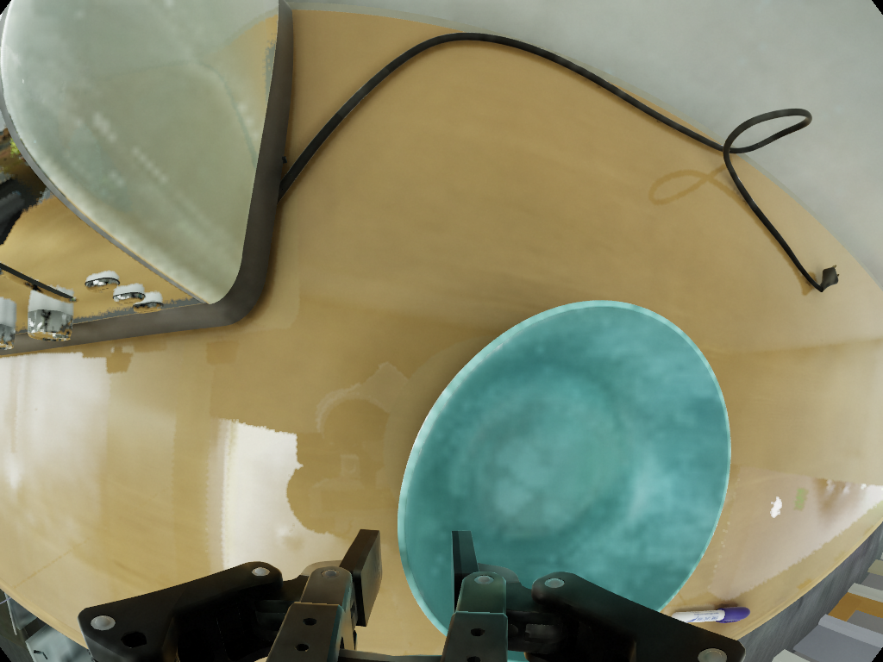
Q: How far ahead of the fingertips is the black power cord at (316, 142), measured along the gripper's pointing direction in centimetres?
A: 3.5 cm
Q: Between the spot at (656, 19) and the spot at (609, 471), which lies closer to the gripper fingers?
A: The spot at (609, 471)
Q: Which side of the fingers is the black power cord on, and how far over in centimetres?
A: 6.3 cm left
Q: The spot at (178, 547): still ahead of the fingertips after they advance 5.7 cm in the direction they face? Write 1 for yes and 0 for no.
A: 0
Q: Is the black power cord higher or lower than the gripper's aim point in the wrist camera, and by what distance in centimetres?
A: 20.4 cm up
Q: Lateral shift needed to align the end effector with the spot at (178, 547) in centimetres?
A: 14.5 cm left
